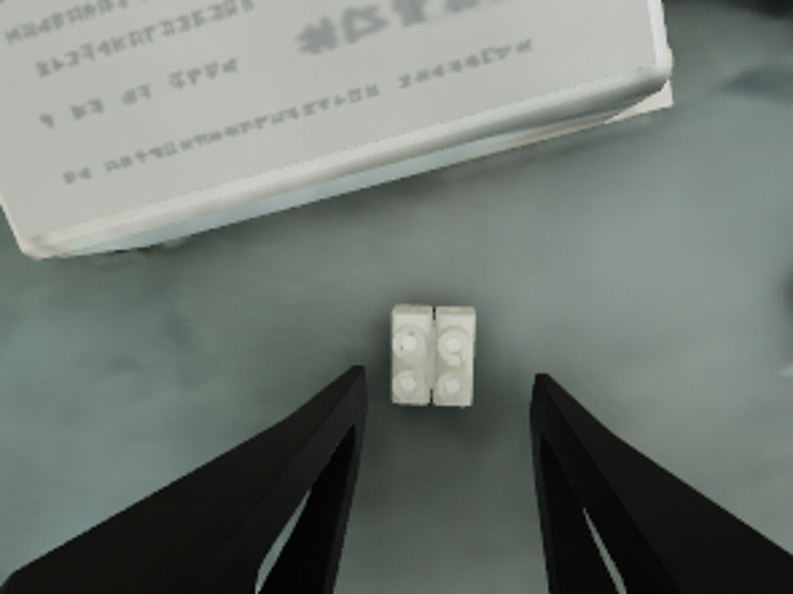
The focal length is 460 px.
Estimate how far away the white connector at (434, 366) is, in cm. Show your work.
True span ≈ 2.1 cm
Edges: (434, 320), (434, 402)
Apparent span = 402 - 320 = 82 px
Depth = focal length * true span / apparent span = 460 * 2.1 / 82 = 11.8 cm
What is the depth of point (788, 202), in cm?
11.2
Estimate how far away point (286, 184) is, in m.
0.08
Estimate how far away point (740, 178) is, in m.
0.11
